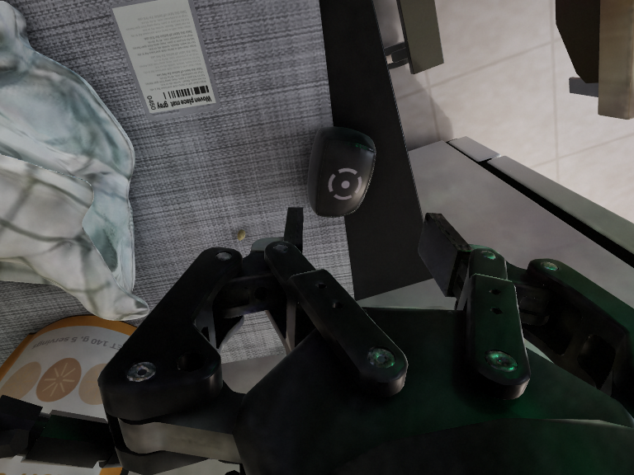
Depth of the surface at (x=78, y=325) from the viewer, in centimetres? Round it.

31 cm

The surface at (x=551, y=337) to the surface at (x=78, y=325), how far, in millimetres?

341 mm

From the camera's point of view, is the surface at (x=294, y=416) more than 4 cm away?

Yep

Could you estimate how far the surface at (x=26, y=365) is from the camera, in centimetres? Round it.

28 cm

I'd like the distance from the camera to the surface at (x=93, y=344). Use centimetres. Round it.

30 cm

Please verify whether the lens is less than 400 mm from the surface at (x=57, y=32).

Yep

